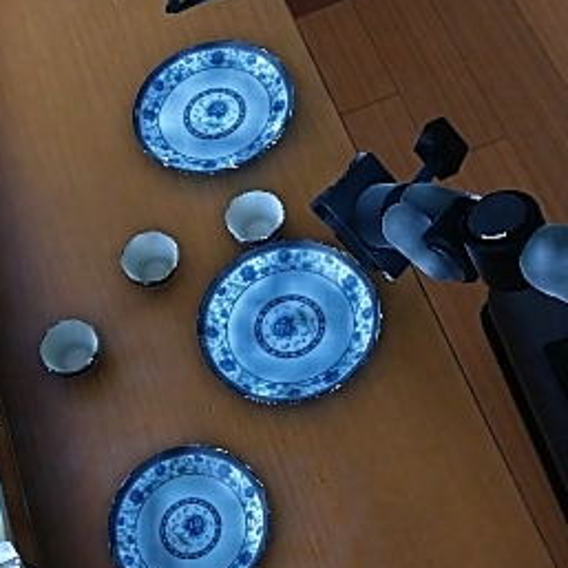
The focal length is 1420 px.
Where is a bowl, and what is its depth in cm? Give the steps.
Location: (255, 208)
Edges: (225, 218), (284, 218)
Size in pixels = 284 - 225 = 59 px
Real size ≈ 5.9 cm
Distance = focal length * real size / size in pixels = 1420 * 5.9 / 59 = 142.0 cm
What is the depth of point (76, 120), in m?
1.608
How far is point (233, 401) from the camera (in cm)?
136.3
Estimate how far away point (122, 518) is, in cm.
131.7
